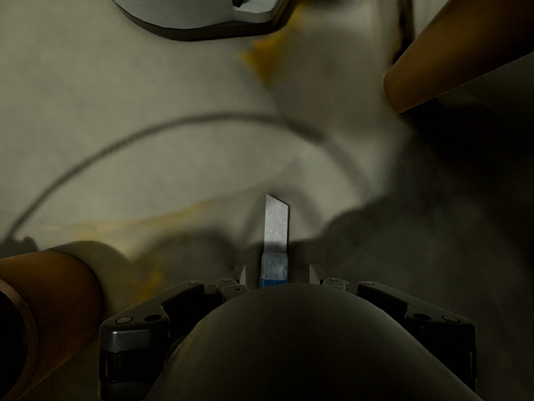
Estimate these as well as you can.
end effector lateral offset to the spot at pixel 426,102 (inches): 5.0 right
the spot at pixel 95,397 left-right offset relative to the gripper (inches): 5.7 left
range to the spot at pixel 426,102 (inches): 8.3
the spot at pixel 404,275 left-right relation to gripper: right
the spot at pixel 404,275 forward offset from the jaw tips along the gripper's pointing direction (inches): 0.5
wrist cam up-down from the gripper's centerline to the spot at pixel 95,397 (inches): 3.8 down
